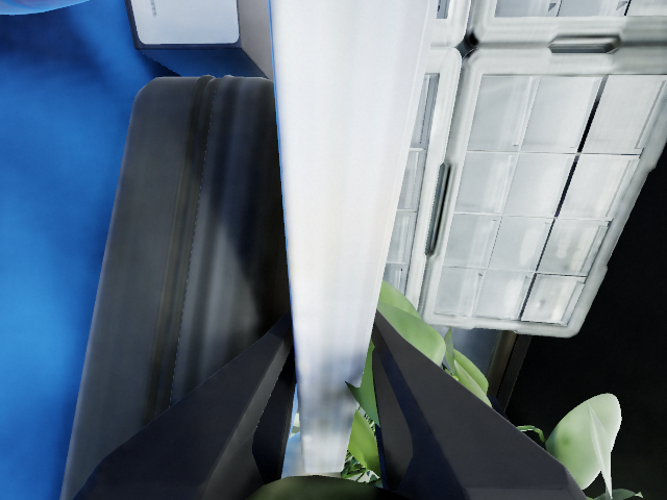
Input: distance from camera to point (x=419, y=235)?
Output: 235 mm from the camera.
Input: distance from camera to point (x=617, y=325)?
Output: 285 mm from the camera.
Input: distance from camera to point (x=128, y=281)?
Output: 82 mm from the camera.
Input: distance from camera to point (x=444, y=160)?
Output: 214 mm from the camera.
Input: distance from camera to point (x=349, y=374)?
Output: 73 mm from the camera.
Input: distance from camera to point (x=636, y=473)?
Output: 255 mm from the camera.
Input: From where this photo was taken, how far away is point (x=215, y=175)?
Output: I'd say 85 mm.
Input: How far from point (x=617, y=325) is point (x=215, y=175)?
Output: Somewhere around 483 mm.
